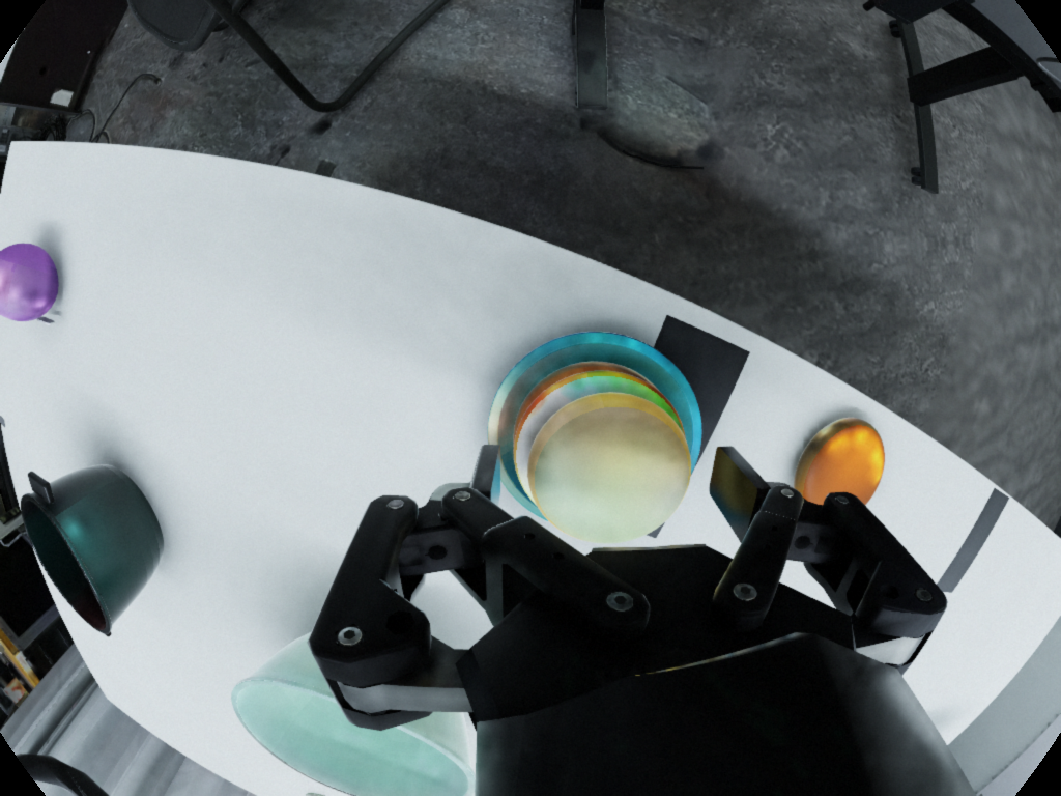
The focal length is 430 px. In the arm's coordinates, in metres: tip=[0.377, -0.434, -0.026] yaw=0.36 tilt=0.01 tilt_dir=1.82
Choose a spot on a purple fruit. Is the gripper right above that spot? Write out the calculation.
Purple fruit: pixel (54, 289)
Where the gripper would land: (606, 452)
Gap right in the image: about -0.389 m
Gap up in the image: about 0.094 m
Image right, in the arm's axes = (cos(yaw), sin(yaw)) = (cos(0.36), sin(0.36)) = (0.936, 0.352)
Image up, in the arm's axes = (-sin(yaw), cos(yaw)) = (-0.352, 0.936)
Move = gap right * image right + gap up * image up = -0.389 * (0.936, 0.352) + 0.094 * (-0.352, 0.936) = (-0.397, -0.049) m
New position = tip + move = (0.377, -0.434) + (-0.397, -0.049) = (-0.020, -0.483) m
Length of the move = sqrt((-0.397)^2 + (-0.049)^2) = 0.400 m
Lined up (within 0.02 m)? 0.400 >= 0.02, so no
